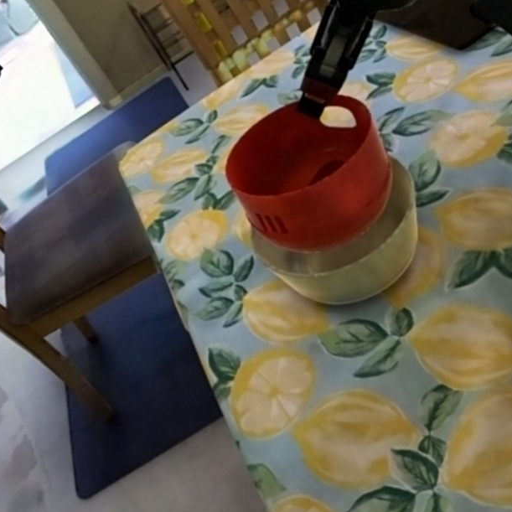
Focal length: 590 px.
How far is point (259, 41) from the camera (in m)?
1.250
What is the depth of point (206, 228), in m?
0.667
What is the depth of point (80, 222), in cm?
135.0
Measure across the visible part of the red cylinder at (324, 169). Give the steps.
Physical span ~ 11.4 cm
Edge pixels: (243, 210), (381, 141)
Span in pixels = sqrt((381 - 243)**2 + (210 - 141)**2) = 154 px
